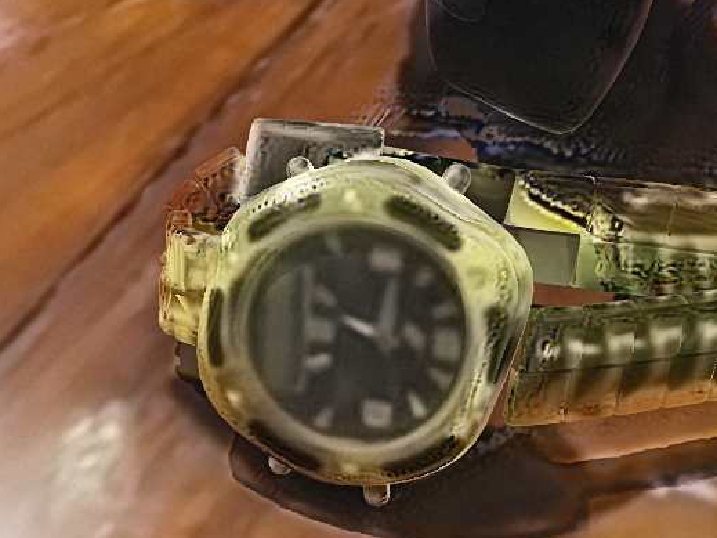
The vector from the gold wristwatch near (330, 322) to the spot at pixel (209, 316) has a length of 16 millimeters.
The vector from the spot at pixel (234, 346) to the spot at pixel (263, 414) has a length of 10 millimeters.
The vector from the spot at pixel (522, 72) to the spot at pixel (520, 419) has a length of 65 millimeters.
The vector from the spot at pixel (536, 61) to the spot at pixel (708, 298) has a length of 56 millimeters.
